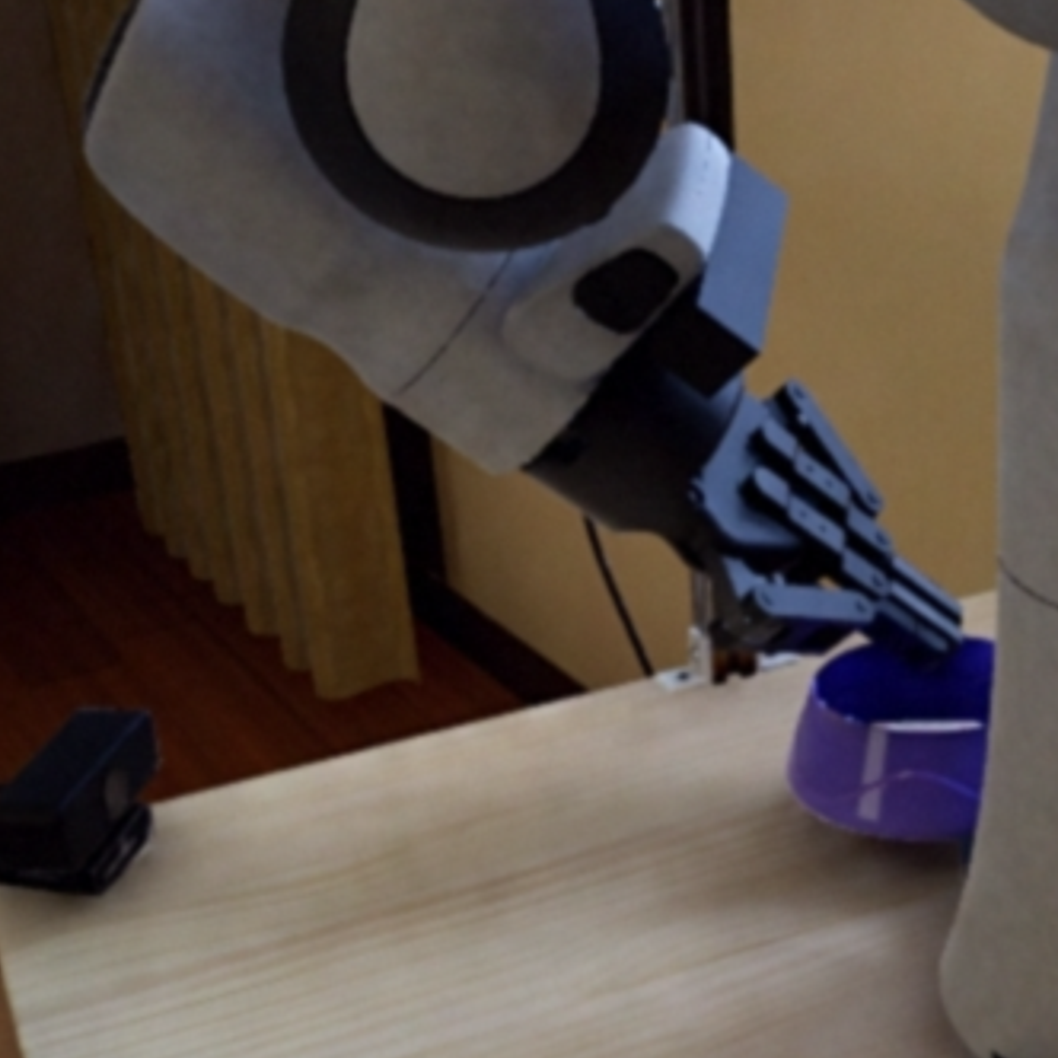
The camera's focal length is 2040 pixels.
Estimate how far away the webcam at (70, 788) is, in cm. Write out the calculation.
Physical size ≈ 6.6 cm
Edge pixels: (64, 891), (75, 714)
Apparent size = √((75 − 64)² + (891 − 714)²) = 177 px
Depth = focal length × physical size ÷ apparent size = 2040 × 6.6 ÷ 177 = 76.1 cm
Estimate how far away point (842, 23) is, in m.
1.511
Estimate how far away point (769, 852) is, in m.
0.722
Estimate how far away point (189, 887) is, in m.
0.726
